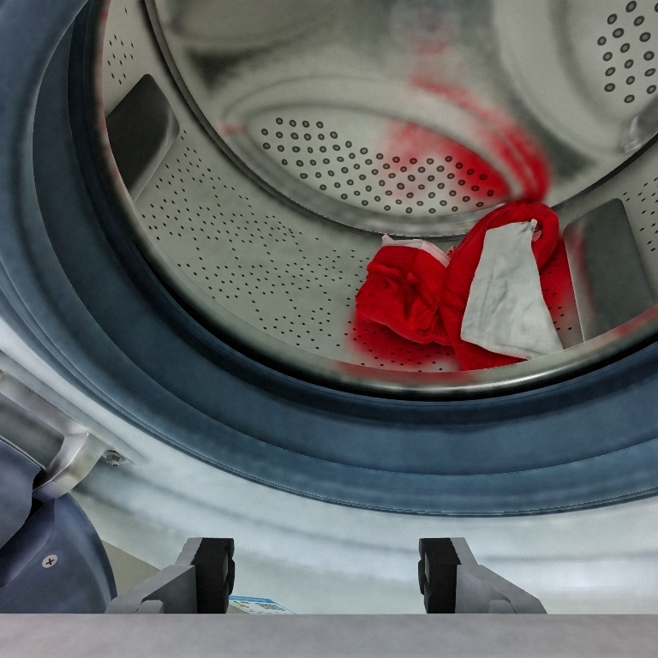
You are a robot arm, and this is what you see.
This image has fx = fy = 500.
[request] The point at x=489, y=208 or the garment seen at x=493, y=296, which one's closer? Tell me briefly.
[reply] Going with the garment seen at x=493, y=296.
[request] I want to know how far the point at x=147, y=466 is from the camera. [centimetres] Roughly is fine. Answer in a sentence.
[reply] The camera is 32 cm from the point at x=147, y=466.
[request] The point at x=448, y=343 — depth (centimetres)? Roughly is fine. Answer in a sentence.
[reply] It's 50 cm away.
